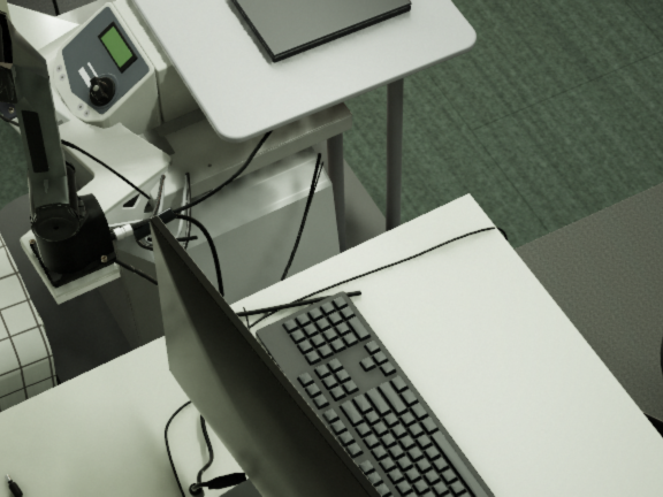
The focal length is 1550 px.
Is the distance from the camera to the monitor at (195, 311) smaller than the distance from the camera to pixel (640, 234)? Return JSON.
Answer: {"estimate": true}
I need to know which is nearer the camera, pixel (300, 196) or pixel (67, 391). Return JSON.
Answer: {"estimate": "pixel (67, 391)"}
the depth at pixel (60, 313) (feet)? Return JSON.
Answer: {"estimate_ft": 8.9}
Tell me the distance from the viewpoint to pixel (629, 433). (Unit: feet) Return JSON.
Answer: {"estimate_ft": 6.4}
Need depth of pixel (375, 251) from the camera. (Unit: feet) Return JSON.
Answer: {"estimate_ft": 6.9}
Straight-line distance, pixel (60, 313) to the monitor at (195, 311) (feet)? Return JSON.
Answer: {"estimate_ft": 3.7}
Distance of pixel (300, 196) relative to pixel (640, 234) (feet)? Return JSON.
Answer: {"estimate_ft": 3.0}
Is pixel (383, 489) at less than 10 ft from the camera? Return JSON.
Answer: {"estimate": true}
